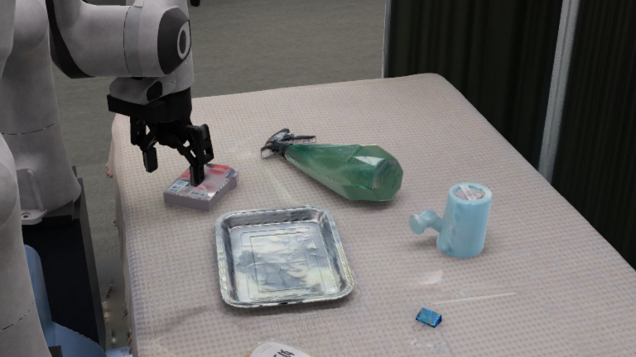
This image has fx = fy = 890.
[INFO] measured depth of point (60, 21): 3.7 feet
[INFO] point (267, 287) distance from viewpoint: 4.1 feet
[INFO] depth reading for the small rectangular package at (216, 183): 4.9 feet
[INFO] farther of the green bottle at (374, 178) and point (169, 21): the green bottle at (374, 178)
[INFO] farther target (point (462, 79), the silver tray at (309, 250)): point (462, 79)
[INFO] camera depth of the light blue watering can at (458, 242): 4.3 feet
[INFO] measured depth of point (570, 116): 6.8 feet
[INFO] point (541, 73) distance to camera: 7.0 feet
